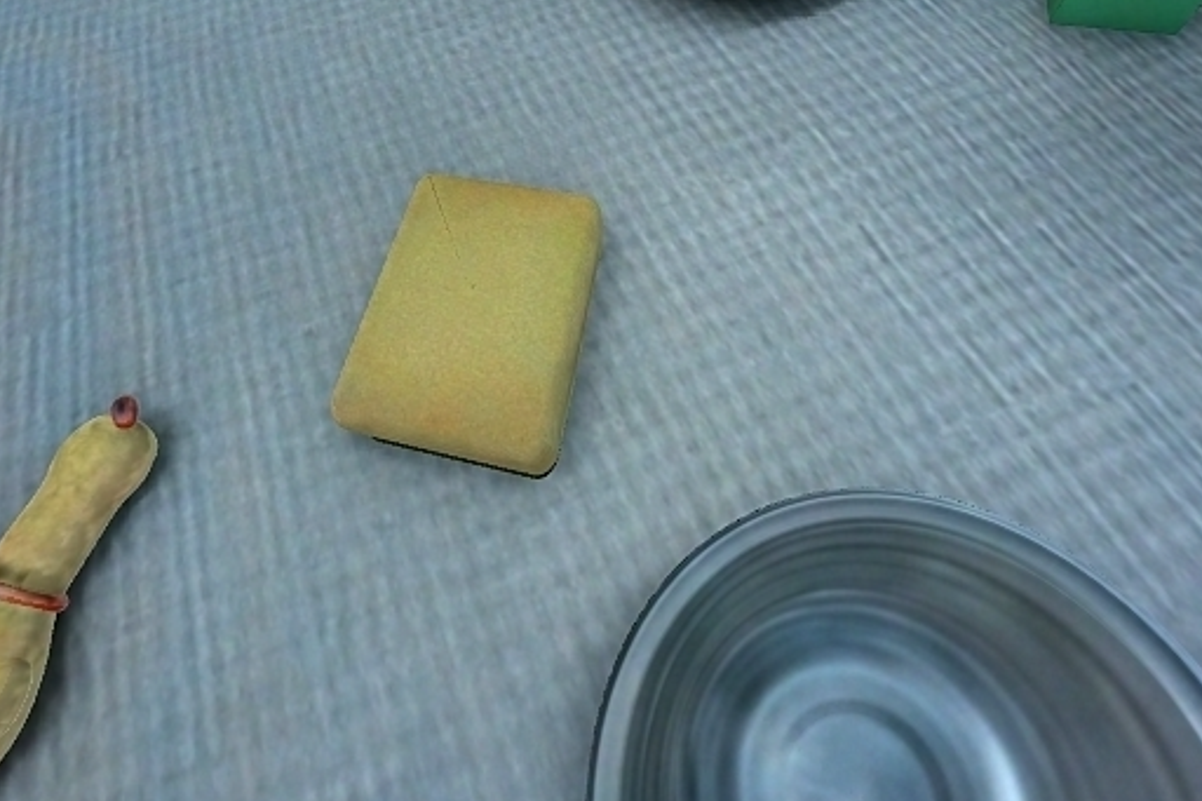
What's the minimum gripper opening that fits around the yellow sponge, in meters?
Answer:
0.070 metres
